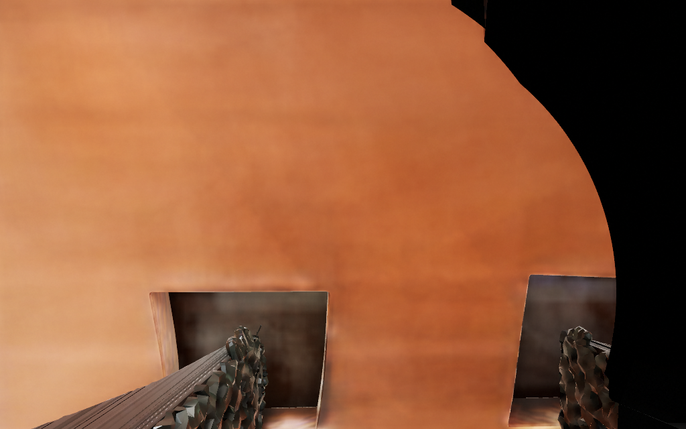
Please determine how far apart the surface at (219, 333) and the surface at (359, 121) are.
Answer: about 7.0 cm
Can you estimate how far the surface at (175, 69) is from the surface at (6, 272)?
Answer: about 5.1 cm
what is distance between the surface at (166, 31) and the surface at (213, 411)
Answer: about 5.8 cm
